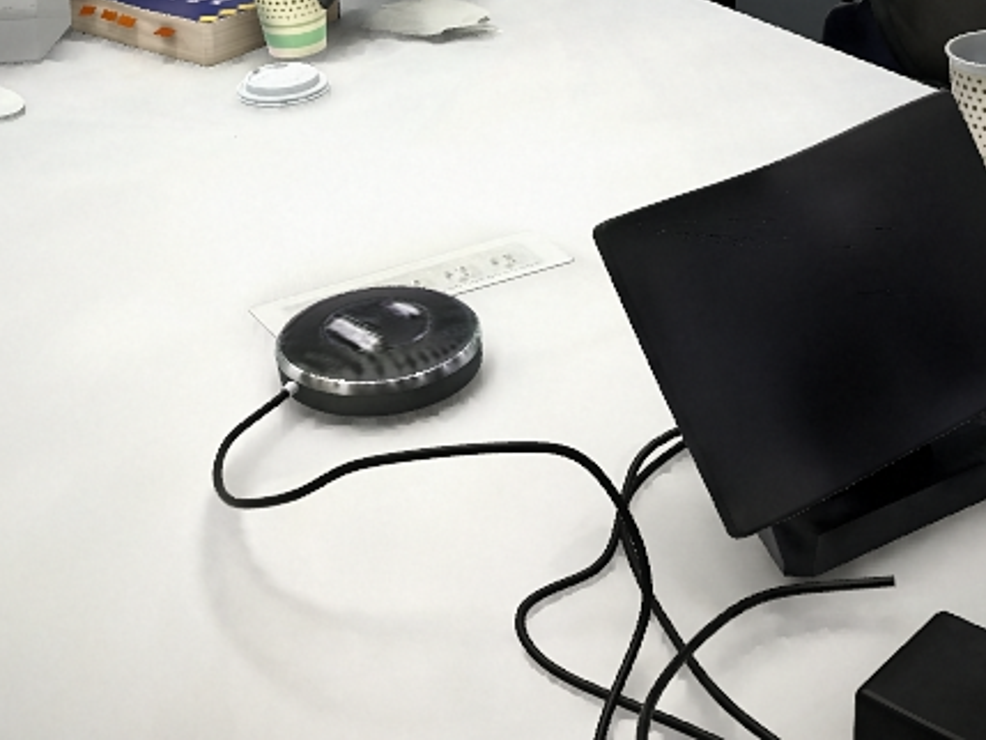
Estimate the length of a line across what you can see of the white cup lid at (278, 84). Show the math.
Real size ≈ 8.9 cm
Opposite edges: (236, 91), (328, 78)
Size in the image = √((328 - 236)² + (91 - 78)²) = 93 px
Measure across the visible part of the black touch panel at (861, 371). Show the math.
Real size ≈ 22.0 cm
Opposite edges: (772, 162), (928, 525)
Size in the image = √((928 - 772)² + (525 - 162)²) = 395 px
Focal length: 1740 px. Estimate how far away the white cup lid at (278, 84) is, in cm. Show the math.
Depth = focal length × real size / size in the image = 1740 × 8.9 / 93 = 166.5 cm
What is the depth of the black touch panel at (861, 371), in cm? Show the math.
Depth = focal length × real size / size in the image = 1740 × 22.0 / 395 = 96.9 cm
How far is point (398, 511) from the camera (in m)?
1.020
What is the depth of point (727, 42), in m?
1.733
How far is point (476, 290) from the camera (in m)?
1.274
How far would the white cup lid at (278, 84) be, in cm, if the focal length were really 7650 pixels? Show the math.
Depth = focal length × real size / size in the image = 7650 × 8.9 / 93 = 732.1 cm
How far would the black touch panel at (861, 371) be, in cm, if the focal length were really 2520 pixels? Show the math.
Depth = focal length × real size / size in the image = 2520 × 22.0 / 395 = 140.4 cm
